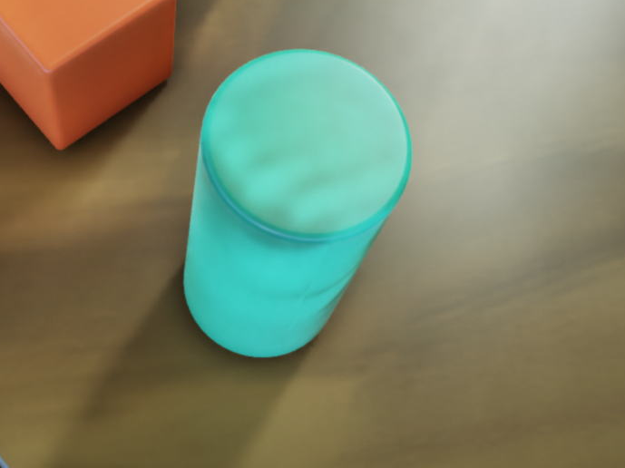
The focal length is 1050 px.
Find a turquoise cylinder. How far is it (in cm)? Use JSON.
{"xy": [292, 156], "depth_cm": 13.9}
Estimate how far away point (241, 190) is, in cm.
13.7
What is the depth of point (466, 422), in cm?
19.3
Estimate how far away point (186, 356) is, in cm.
19.1
